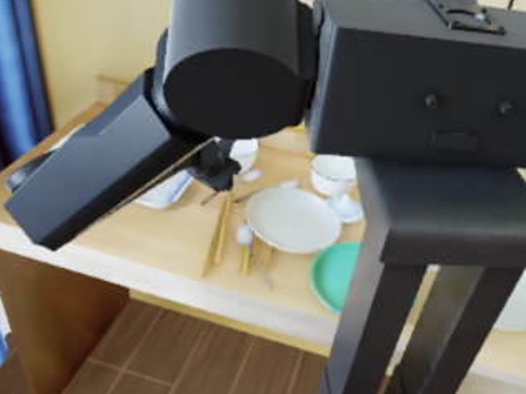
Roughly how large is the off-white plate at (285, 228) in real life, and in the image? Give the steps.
Actual size ≈ 19.1 cm
Edge pixels: (246, 219), (339, 219)
Size in the image = 339 - 246 = 93 px
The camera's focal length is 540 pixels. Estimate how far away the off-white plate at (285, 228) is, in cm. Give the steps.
Depth = focal length × actual size / size in the image = 540 × 19.1 / 93 = 110.9 cm
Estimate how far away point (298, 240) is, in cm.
106.0
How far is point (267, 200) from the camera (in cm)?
112.7
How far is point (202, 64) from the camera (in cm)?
42.6
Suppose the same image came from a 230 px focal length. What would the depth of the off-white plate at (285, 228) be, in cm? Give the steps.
Depth = focal length × actual size / size in the image = 230 × 19.1 / 93 = 47.2 cm
